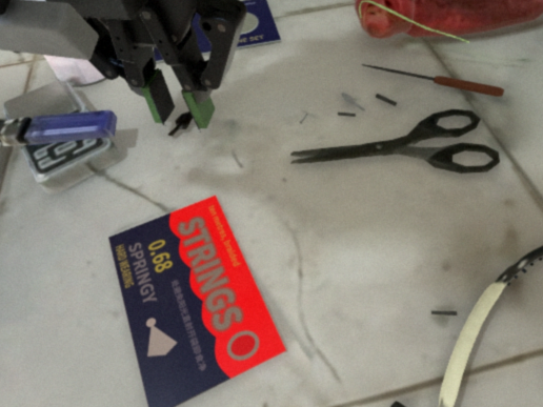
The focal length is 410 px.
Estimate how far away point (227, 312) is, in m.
0.258
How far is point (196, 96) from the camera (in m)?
0.317
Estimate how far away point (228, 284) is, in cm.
26.9
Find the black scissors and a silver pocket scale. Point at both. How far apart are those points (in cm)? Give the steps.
Black scissors: at (429, 130), depth ≈ 33.8 cm
Silver pocket scale: at (77, 157), depth ≈ 32.6 cm
Difference in the image plane ≈ 28.2 cm
Depth difference = 33.8 − 32.6 = 1.2 cm
Distance = √(difference in the image plane² + depth difference²) = √(28.2² + 1.2²) = 28.2 cm
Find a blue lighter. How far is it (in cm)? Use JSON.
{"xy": [20, 130], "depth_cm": 32.8}
